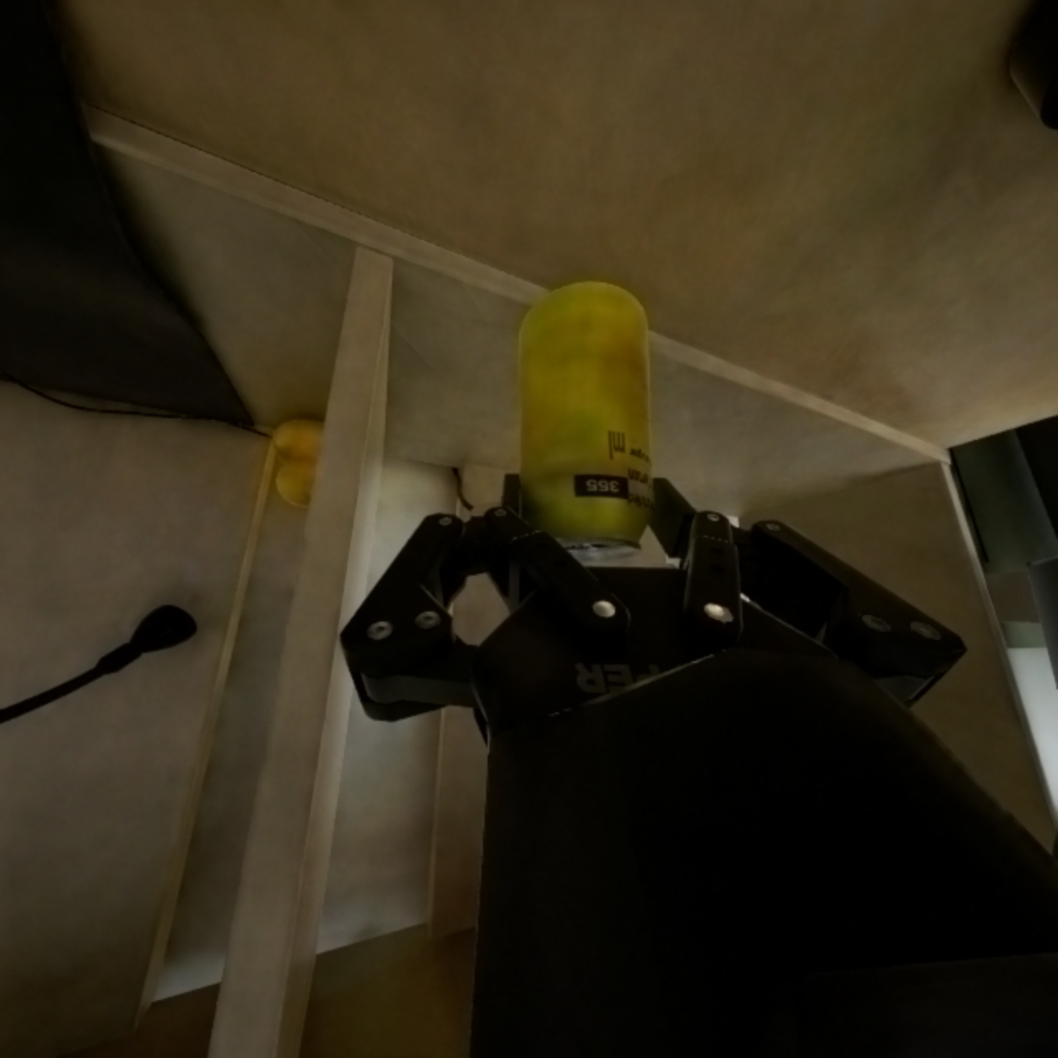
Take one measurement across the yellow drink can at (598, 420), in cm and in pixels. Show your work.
Physical size ≈ 5.7 cm
Edges: (520, 424), (649, 419)
Size in the image = √((649 - 520)² + (424 - 419)²) = 129 px
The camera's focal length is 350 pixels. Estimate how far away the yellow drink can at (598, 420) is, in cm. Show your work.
Depth = focal length × physical size / size in the image = 350 × 5.7 / 129 = 15.5 cm
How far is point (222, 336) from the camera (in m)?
0.23
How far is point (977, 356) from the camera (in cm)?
26.3
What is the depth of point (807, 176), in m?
0.16
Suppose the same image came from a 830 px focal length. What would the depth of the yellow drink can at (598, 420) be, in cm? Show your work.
Depth = focal length × physical size / size in the image = 830 × 5.7 / 129 = 36.7 cm
